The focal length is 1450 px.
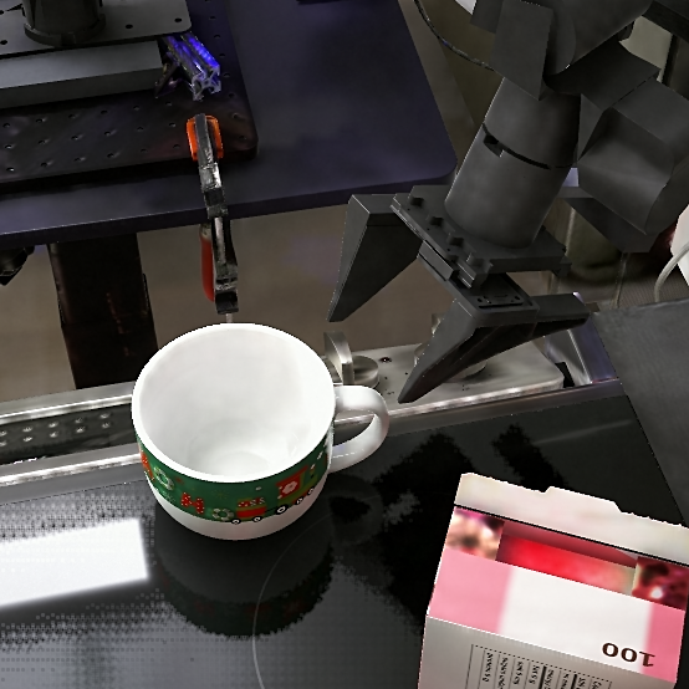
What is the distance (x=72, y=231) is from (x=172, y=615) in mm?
344

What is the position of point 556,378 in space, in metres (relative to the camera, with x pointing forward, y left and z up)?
(0.994, -0.145, -0.023)

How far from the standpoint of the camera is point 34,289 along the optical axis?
90.55 inches

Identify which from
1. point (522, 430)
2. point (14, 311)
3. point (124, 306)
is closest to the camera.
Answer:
point (522, 430)

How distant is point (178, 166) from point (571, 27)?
47.0 centimetres

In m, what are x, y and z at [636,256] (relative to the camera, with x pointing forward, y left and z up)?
(2.150, -0.433, 0.130)

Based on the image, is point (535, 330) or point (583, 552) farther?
point (535, 330)

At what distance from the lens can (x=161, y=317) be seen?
226.4 cm

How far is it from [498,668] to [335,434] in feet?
0.892

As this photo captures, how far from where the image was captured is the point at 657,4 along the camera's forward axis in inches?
44.77

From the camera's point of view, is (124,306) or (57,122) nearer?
(57,122)

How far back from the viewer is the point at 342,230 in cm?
239.3

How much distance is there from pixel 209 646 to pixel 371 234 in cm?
26.2

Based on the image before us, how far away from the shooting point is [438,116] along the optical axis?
3.836ft

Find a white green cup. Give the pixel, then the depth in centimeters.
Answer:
[234,411], 95.2 centimeters

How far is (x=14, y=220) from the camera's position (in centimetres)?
108.9

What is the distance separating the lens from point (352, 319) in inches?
89.25

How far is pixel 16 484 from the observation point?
0.935 m
